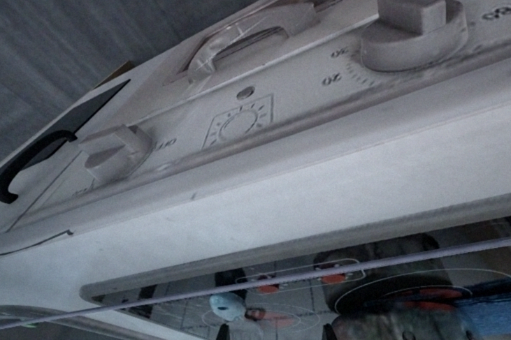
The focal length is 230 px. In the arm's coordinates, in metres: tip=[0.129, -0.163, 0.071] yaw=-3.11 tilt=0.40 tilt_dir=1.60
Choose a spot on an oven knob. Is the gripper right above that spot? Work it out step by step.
Oven knob: at (126, 142)
Spot straight below the gripper: (274, 262)
Gap right in the picture ≈ -0.090 m
Gap up in the picture ≈ 0.025 m
Picture right, in the arm's axes = (cos(yaw), sin(yaw)) = (cos(-3.11), sin(-3.11)) = (-1.000, -0.032)
Picture up, in the arm's axes = (-sin(yaw), cos(yaw)) = (0.032, -1.000)
Move = gap right · picture right + gap up · picture up = -0.090 · (-1.000, -0.032) + 0.025 · (0.032, -1.000) = (0.091, -0.022) m
Target = tip + move = (0.129, -0.163) + (0.091, -0.022) = (0.220, -0.185) m
Distance to move = √(0.091² + (-0.022)²) = 0.094 m
Lined up (within 0.02 m)? 0.094 ≥ 0.02, so no
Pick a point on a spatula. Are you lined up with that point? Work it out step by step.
Spatula: at (231, 308)
Spot straight below the gripper: (274, 262)
Gap right in the picture ≈ -0.023 m
Gap up in the picture ≈ -0.029 m
Picture right, in the arm's axes = (cos(yaw), sin(yaw)) = (cos(-3.11), sin(-3.11)) = (-1.000, -0.032)
Picture up, in the arm's axes = (-sin(yaw), cos(yaw)) = (0.032, -1.000)
Move = gap right · picture right + gap up · picture up = -0.023 · (-1.000, -0.032) + (-0.029) · (0.032, -1.000) = (0.022, 0.030) m
Target = tip + move = (0.129, -0.163) + (0.022, 0.030) = (0.151, -0.133) m
Distance to move = √(0.022² + 0.030²) = 0.037 m
Lined up (within 0.02 m)? 0.037 ≥ 0.02, so no
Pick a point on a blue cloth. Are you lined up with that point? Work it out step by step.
Blue cloth: at (494, 312)
Spot straight below the gripper: (274, 262)
Gap right in the picture ≈ 0.140 m
Gap up in the picture ≈ -0.061 m
Picture right, in the arm's axes = (cos(yaw), sin(yaw)) = (cos(-3.11), sin(-3.11)) = (-1.000, -0.032)
Picture up, in the arm's axes = (-sin(yaw), cos(yaw)) = (0.032, -1.000)
Move = gap right · picture right + gap up · picture up = 0.140 · (-1.000, -0.032) + (-0.061) · (0.032, -1.000) = (-0.142, 0.057) m
Target = tip + move = (0.129, -0.163) + (-0.142, 0.057) = (-0.013, -0.106) m
Distance to move = √((-0.142)² + 0.057²) = 0.153 m
Lined up (within 0.02 m)? 0.153 ≥ 0.02, so no
